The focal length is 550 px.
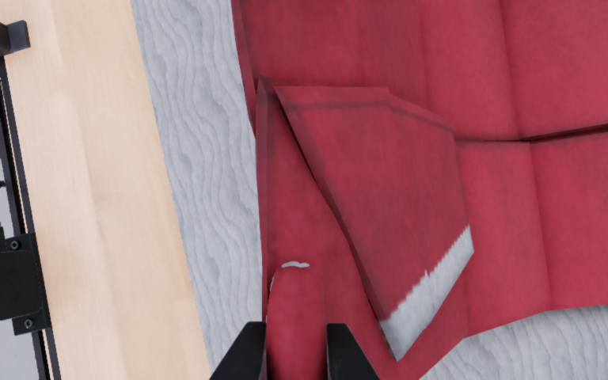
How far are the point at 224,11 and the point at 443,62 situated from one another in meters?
0.142

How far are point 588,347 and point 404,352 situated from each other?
6.87 inches

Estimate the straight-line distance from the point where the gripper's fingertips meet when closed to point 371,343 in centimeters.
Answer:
4.3

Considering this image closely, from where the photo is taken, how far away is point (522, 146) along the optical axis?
279 mm

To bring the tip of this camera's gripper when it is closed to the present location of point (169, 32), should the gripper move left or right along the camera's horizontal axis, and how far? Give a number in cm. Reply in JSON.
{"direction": "left", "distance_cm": 8.0}

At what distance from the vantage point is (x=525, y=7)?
29.0 centimetres

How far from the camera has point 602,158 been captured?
278 mm

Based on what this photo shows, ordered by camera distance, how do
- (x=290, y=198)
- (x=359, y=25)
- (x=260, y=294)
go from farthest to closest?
(x=260, y=294), (x=359, y=25), (x=290, y=198)

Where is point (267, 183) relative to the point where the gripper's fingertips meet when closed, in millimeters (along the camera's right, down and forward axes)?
(-7, -34, 15)

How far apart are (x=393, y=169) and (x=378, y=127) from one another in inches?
0.56

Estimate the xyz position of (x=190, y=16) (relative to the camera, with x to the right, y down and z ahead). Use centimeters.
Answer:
(-6.9, -10.5, 33.2)

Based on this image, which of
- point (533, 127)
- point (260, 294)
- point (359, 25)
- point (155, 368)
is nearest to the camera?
point (359, 25)

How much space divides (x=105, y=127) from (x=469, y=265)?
298 millimetres

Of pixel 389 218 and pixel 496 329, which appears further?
pixel 496 329

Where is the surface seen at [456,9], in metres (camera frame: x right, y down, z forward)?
(0.074, -0.088, 0.267)

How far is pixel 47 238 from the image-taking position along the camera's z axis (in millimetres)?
421

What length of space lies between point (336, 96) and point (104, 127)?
1.022 feet

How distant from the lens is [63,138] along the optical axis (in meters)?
0.425

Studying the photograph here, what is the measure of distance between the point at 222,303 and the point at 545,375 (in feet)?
0.586

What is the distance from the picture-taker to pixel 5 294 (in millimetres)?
379

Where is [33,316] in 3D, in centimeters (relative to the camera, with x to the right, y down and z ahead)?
(-20.4, 9.5, 41.3)

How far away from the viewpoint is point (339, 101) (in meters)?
0.153

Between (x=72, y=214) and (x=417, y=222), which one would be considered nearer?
(x=417, y=222)

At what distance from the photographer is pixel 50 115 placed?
428 millimetres

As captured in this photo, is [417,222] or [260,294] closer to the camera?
[417,222]

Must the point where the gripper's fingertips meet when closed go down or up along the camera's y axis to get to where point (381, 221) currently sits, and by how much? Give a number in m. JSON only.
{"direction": "up", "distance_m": 0.023}

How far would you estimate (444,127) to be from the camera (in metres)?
0.225
